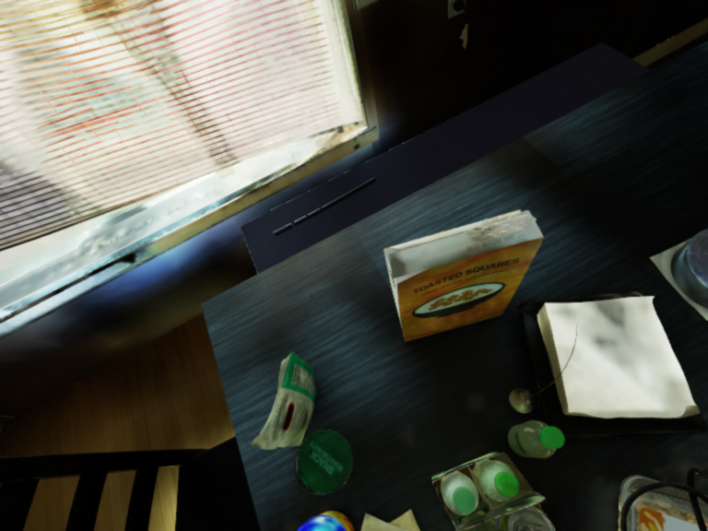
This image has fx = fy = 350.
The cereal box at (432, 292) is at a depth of 19.9 inches.
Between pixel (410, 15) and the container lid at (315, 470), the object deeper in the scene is pixel (410, 15).
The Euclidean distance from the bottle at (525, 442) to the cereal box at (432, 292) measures 9.6 inches.
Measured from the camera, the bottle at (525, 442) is 19.3 inches away.
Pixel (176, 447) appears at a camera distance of 55.5 inches.
